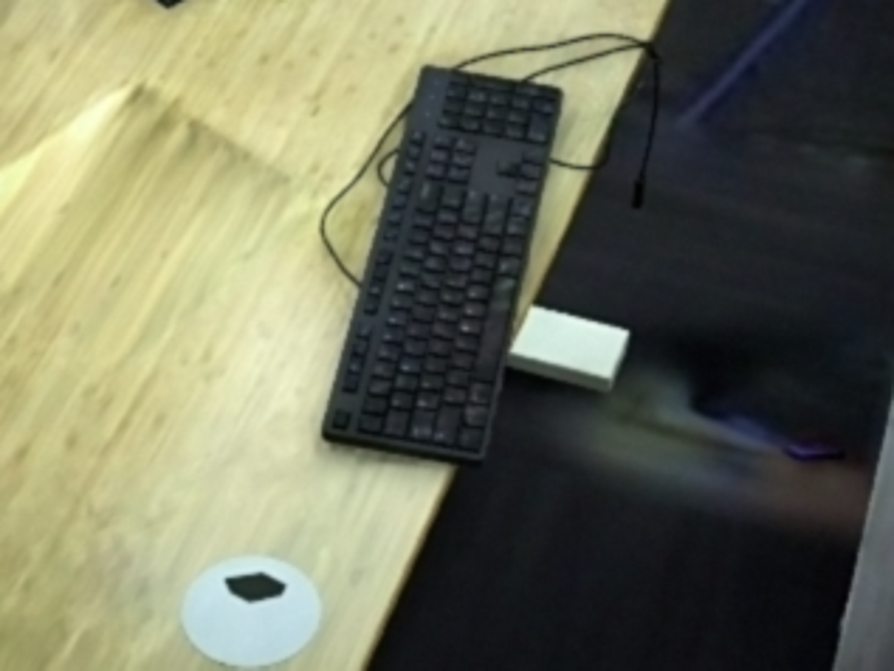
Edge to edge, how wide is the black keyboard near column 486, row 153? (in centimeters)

13 cm

